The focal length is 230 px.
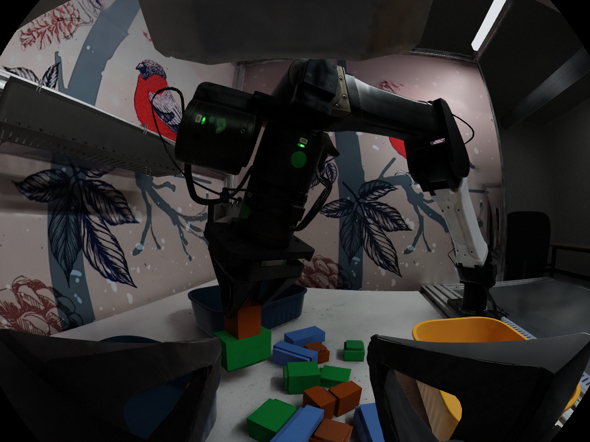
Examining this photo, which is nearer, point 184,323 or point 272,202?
point 272,202

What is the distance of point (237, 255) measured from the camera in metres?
0.178

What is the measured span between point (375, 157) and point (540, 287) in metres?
0.800

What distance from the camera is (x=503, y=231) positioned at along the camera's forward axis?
63.6 centimetres

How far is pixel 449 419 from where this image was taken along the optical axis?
0.110 m

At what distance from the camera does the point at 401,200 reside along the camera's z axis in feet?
2.368

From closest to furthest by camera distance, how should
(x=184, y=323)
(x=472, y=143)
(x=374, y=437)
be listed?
(x=374, y=437), (x=184, y=323), (x=472, y=143)

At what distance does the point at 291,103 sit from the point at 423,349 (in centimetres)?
18.7

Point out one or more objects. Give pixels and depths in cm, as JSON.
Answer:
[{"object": "orange-brown toy brick", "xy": [343, 395], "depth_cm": 19.3}, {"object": "blue toy brick", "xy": [308, 419], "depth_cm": 15.8}, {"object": "green toy brick", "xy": [253, 358], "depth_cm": 24.1}]

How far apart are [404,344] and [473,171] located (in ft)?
2.930

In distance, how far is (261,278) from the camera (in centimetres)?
20.4

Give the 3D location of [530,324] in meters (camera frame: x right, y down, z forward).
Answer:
(0.520, 0.228, 0.284)

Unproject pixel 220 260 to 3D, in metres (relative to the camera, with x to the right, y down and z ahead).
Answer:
(-0.065, 0.034, 0.193)

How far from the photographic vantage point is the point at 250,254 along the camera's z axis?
18.6cm

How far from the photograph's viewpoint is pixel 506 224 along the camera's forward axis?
0.633 meters

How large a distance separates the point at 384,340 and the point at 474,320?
34.4cm

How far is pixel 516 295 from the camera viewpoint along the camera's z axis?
46.5 cm

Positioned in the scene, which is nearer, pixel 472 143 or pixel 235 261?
pixel 235 261
